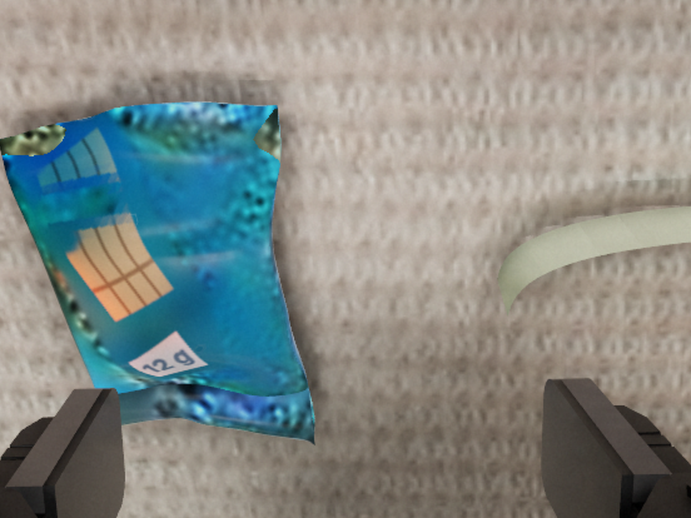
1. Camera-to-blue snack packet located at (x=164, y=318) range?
201 millimetres.
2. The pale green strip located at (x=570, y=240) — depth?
207 millimetres.
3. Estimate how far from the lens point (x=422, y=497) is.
249 millimetres.
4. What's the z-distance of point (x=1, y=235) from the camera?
213 millimetres.
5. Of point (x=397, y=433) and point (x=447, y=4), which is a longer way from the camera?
Point (x=397, y=433).
